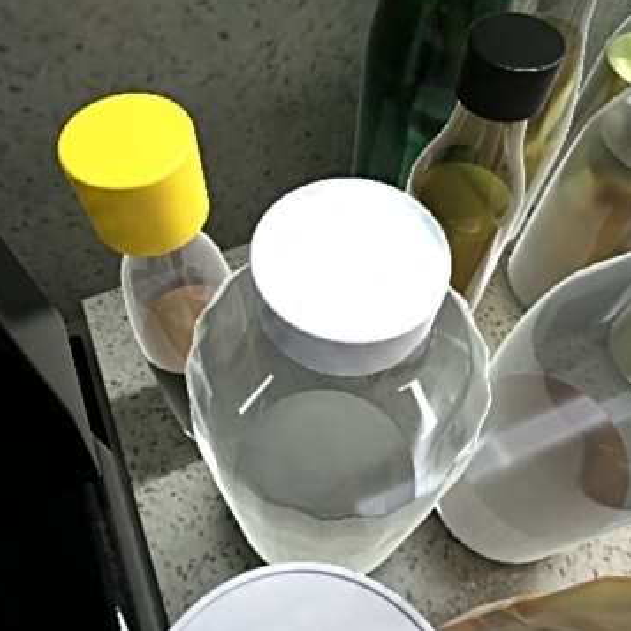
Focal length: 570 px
Is the spot at pixel 161,474 less than 22 inches out from the lens? Format: JSON Answer: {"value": true}
i need the depth for the spot at pixel 117,403
Answer in inches. Format: JSON Answer: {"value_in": 12.6}
Work out how far the spot at pixel 161,456 is from the camera's viewpoint. Answer in inches. Format: JSON Answer: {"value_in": 12.0}
From the camera, how far is the spot at pixel 234,145, in inches? Format: JSON Answer: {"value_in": 11.8}
Is the spot at pixel 209,135 nearer the camera than the spot at pixel 38,38 is? Format: JSON Answer: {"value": false}
